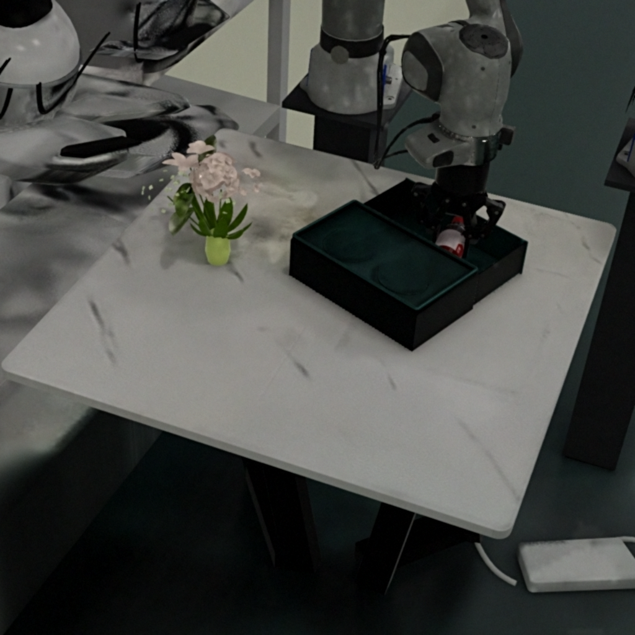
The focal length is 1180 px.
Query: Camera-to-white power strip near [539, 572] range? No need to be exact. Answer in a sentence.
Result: The distance between the lens and the white power strip near [539, 572] is 2.2 m.
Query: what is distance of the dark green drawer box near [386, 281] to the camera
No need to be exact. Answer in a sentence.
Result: In this image, the depth of the dark green drawer box near [386, 281] is roughly 1.7 m.
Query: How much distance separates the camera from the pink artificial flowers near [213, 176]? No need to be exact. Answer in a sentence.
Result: The image puts the pink artificial flowers near [213, 176] at a depth of 1.7 m.
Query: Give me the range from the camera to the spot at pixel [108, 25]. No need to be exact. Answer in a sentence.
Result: The depth of the spot at pixel [108, 25] is 2.3 m.
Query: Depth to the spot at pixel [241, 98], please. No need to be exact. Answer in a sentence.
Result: In this image, the depth of the spot at pixel [241, 98] is roughly 3.1 m.
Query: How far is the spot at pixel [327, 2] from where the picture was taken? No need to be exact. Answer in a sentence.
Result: The estimated depth of the spot at pixel [327, 2] from the camera is 2.1 m.
